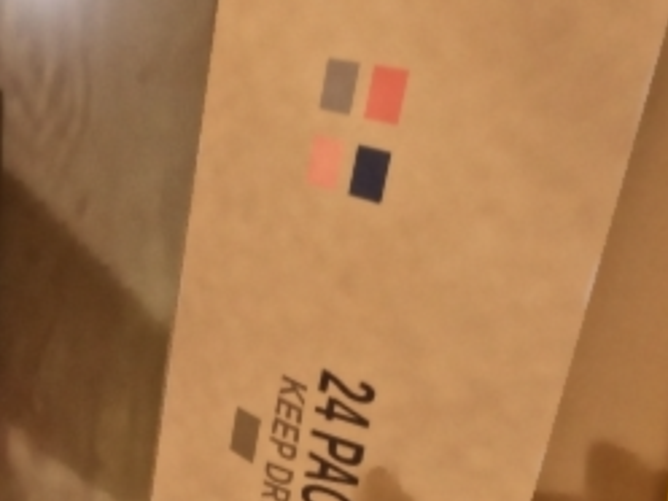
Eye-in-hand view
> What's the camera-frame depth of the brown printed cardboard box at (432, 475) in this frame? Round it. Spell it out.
Twenty centimetres.
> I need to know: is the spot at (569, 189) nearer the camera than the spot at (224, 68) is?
Yes.
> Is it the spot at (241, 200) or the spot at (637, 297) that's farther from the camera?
The spot at (637, 297).
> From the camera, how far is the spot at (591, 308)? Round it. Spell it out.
Twenty-seven centimetres.
